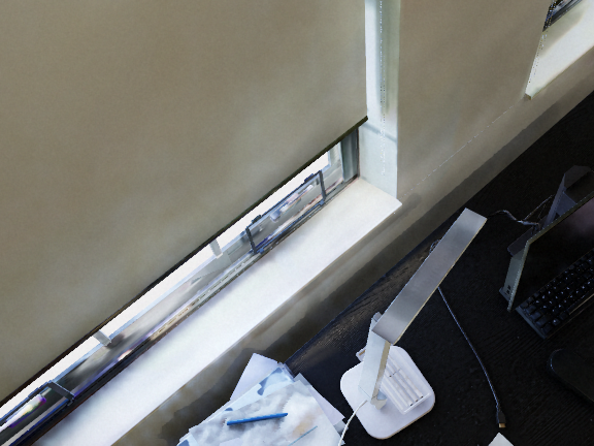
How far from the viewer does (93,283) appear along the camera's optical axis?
50.06 inches

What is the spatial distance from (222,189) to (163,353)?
0.543 m

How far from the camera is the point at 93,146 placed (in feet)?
3.384

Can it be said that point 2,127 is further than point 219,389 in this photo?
No

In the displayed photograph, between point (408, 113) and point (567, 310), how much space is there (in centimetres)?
60.4

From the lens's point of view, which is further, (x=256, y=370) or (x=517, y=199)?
(x=517, y=199)

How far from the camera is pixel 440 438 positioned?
157.9cm

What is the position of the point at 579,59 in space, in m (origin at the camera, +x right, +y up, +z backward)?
(0.787, 0.457, -1.977)

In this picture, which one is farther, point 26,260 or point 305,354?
point 305,354

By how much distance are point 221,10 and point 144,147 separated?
9.84 inches

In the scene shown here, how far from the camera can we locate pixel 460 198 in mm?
2183

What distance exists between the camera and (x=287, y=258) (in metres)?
1.776

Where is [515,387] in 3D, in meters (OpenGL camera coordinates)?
(0.499, -0.377, -1.616)

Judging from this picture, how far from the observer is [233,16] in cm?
105.0

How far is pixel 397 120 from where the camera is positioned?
1.523 m

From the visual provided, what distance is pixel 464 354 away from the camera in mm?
1664

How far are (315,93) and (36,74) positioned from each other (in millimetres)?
603
